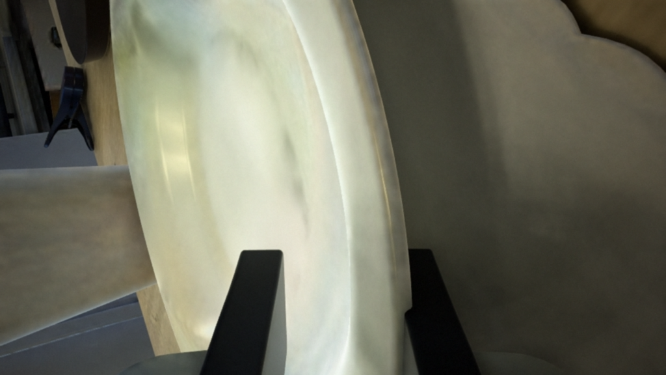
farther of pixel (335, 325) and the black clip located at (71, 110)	black clip located at (71, 110)
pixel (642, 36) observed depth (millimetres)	64
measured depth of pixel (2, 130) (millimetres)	1664
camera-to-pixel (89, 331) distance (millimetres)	1190
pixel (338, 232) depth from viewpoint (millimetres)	122
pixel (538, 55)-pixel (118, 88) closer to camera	pixel (538, 55)
